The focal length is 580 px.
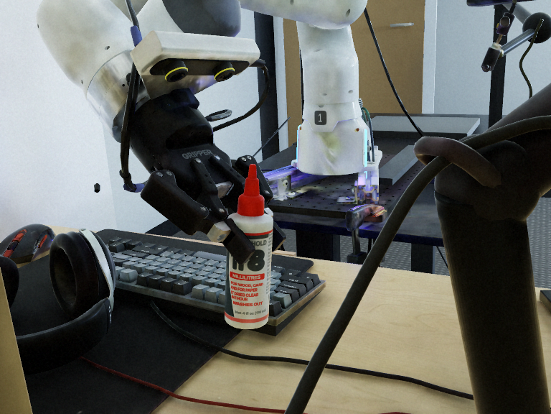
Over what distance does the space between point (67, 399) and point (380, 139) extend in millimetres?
1338

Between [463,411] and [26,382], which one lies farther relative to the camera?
[26,382]

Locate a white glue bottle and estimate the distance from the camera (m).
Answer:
(249, 285), 0.519 m

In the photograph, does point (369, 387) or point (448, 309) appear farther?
point (448, 309)

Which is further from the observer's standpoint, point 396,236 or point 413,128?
point 413,128

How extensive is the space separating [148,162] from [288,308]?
9.26 inches

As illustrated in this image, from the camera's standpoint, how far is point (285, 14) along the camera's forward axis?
1082mm

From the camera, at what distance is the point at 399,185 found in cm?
123.4

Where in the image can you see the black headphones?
[91, 300]

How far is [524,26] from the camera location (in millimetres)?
995

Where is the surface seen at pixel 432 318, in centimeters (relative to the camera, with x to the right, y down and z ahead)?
(18.2, 12.9, 67.3)

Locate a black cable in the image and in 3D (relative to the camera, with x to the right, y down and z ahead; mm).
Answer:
(329, 345), at (21, 54, 228)

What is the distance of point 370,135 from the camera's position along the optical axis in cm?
122.6

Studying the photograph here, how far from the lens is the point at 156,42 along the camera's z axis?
0.477 metres

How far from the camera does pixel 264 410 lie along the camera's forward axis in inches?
20.73

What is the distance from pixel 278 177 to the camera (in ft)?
3.939

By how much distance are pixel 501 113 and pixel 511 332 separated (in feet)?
4.308

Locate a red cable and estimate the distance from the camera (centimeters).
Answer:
(189, 398), 54.0 centimeters

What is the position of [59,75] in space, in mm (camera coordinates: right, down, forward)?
(-564, -343, 1519)

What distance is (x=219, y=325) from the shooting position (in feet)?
2.216

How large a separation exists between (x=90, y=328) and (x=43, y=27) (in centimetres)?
30.9
